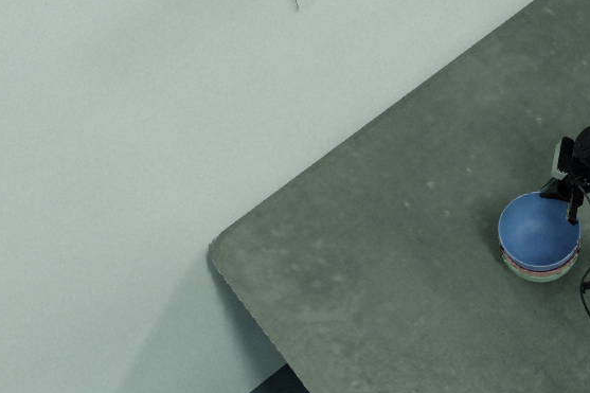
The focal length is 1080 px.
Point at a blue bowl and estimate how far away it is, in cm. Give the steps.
Position in the image: (525, 237)
Edge pixels: (500, 217), (576, 247)
Size in pixels = sqrt((576 - 500)**2 + (247 - 217)**2) = 82 px
True size ~ 14.5 cm
Distance from the camera = focal length * true size / size in pixels = 1080 * 14.5 / 82 = 191.0 cm
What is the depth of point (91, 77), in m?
1.603
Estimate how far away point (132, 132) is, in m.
1.749
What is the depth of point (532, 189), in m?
2.093
